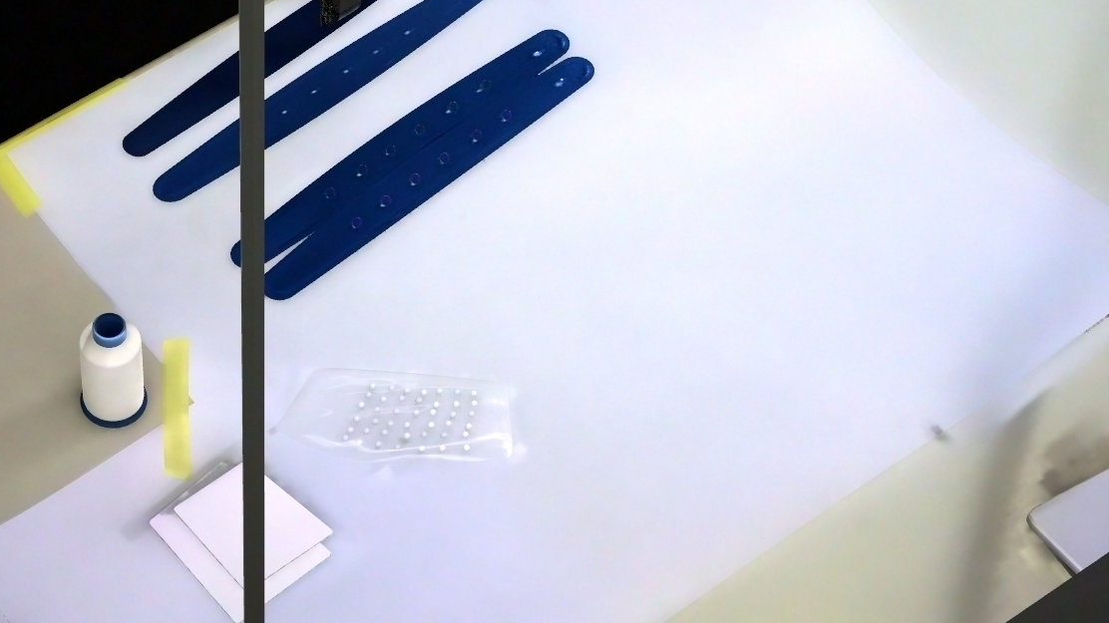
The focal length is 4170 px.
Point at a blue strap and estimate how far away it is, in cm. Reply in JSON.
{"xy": [300, 93], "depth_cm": 379.8}
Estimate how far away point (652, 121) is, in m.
3.80
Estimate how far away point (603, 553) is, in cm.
351.9
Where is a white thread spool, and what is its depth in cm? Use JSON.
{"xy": [121, 392], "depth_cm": 353.6}
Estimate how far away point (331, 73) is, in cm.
381.3
